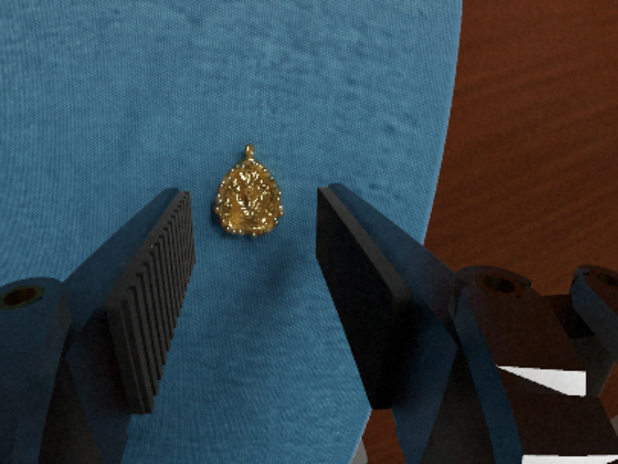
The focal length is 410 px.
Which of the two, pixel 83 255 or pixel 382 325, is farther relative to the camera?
pixel 83 255

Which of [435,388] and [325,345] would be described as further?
[325,345]

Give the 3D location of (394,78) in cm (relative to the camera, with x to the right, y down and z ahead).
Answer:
(2.8, -4.8, 12.1)

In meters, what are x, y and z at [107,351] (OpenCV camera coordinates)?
(-0.025, 0.015, 0.046)

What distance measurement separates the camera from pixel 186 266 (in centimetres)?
9.6

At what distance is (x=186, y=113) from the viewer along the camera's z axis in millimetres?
116

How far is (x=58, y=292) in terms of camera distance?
0.122 ft

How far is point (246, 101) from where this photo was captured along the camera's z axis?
0.385 ft

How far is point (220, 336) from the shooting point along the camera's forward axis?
0.140 meters

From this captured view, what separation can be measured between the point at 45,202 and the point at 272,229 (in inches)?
3.04

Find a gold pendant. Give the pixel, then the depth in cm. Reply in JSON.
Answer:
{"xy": [244, 208], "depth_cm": 12.3}

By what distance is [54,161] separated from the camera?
113mm

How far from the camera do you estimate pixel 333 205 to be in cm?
9.2

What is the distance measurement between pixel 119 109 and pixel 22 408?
11.0 centimetres

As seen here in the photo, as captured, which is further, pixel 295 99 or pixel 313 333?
pixel 313 333

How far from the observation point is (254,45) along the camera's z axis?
113 millimetres

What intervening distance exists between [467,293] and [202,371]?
0.417 ft

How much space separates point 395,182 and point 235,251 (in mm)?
57
